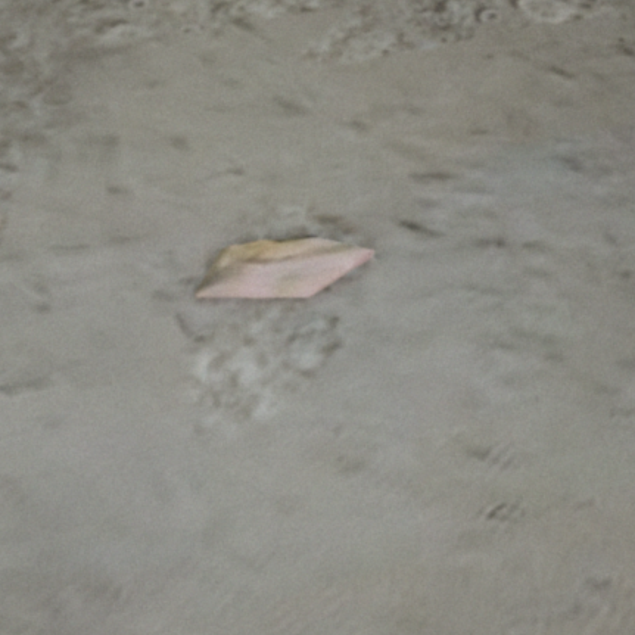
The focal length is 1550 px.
The camera sees pixel x=257, y=280 at a depth of 88.7 cm.
The flat pale pink scrap at pixel x=271, y=264 appears at a camera distance of 89.5 cm.
distance from the flat pale pink scrap at pixel x=271, y=264 to pixel x=344, y=264 is roughly 4.2 cm
Pixel x=327, y=249 lies at roughly 90.2 cm from the camera.
From pixel x=327, y=249 to pixel x=257, y=280 it is 4.7 cm.
The camera is separated from pixel x=344, y=264 by 89.6 cm.
